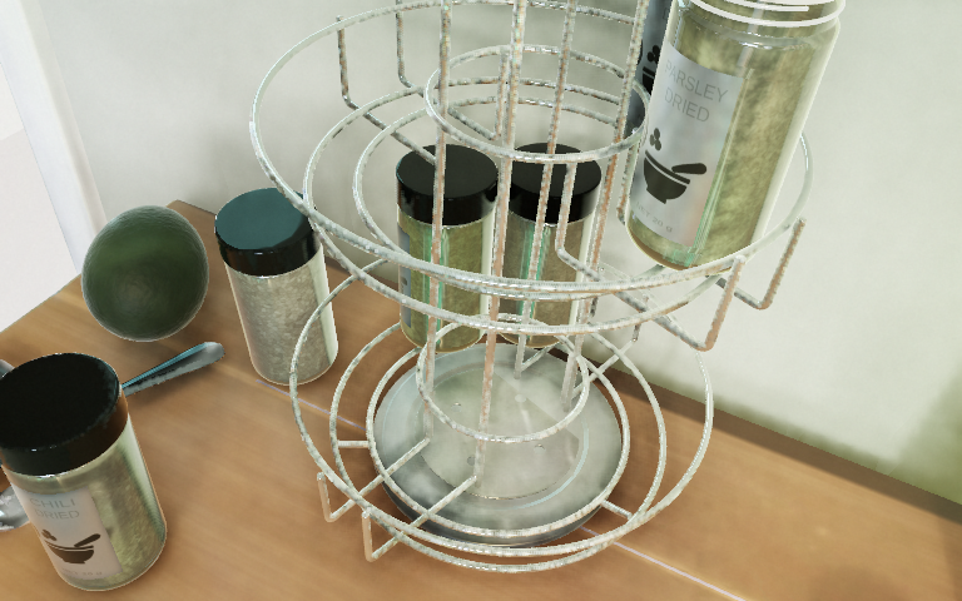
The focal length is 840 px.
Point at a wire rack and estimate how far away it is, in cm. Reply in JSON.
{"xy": [516, 445], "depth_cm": 37.9}
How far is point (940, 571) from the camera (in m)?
0.350
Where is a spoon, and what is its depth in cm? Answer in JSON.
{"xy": [193, 356], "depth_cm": 41.6}
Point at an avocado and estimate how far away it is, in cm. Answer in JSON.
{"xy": [147, 279], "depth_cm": 39.1}
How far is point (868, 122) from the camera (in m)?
0.327
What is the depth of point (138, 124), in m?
0.525
